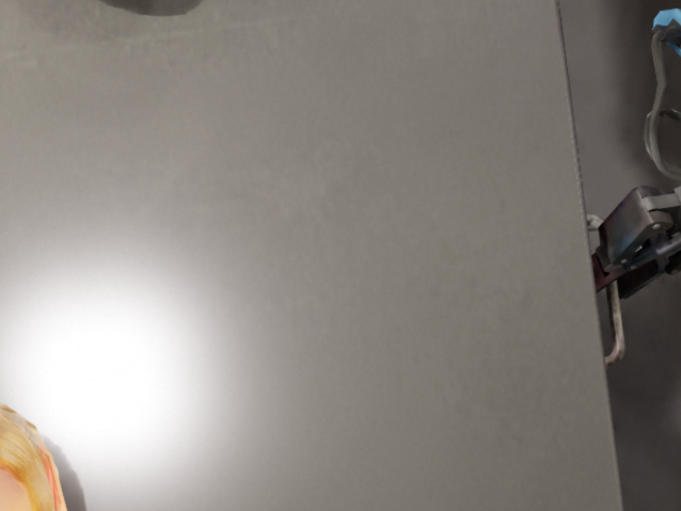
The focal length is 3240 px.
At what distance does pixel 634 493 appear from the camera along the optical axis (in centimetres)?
292.8

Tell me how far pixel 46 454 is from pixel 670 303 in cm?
107.5

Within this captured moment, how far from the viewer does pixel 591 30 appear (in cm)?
299.9

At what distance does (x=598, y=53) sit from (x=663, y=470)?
390 mm

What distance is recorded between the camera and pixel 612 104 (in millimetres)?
2986

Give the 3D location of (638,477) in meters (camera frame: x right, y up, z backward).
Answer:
(0.269, -0.200, -2.930)

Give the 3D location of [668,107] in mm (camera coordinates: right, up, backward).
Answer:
(302, 136, -2982)

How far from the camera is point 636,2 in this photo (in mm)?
3000

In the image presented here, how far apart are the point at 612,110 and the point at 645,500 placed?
36.0cm

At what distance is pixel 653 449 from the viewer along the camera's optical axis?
2.93m

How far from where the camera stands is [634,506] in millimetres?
2926

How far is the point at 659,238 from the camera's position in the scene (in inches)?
81.91

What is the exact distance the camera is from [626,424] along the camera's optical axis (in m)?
2.94

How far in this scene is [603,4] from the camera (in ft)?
9.85

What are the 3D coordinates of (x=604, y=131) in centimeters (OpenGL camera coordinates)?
(24.3, 11.4, -298.3)

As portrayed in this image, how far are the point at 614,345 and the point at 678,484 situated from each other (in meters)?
0.82
